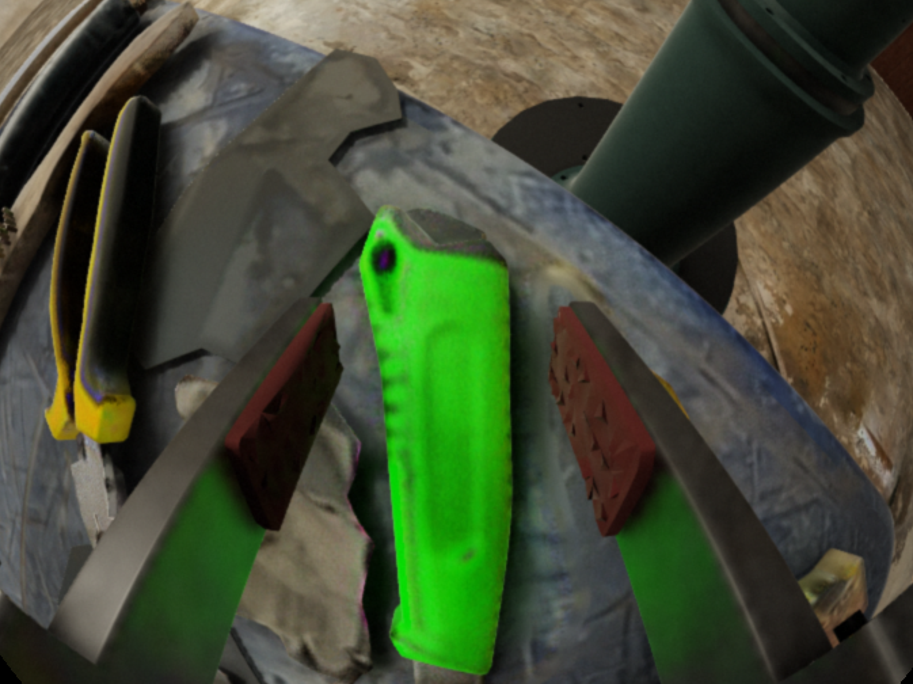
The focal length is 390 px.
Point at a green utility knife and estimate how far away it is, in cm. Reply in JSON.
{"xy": [451, 407], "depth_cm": 8.4}
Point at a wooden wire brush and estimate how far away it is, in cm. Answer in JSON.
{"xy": [30, 215], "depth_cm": 9.3}
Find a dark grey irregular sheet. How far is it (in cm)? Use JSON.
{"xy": [209, 273], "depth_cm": 10.3}
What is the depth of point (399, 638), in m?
0.07
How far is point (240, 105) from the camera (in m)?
0.12
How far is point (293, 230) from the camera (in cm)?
10.6
